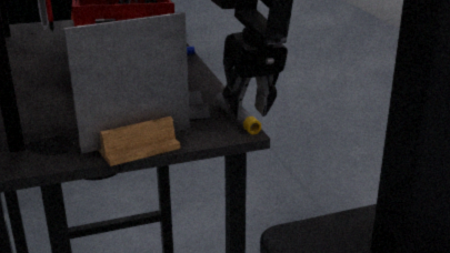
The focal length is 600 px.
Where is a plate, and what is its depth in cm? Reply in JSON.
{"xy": [131, 92], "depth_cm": 88.1}
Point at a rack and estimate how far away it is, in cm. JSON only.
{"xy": [150, 134], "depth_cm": 90.7}
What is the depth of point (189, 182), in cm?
247.0
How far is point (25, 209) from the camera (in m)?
2.265
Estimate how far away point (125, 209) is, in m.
2.285
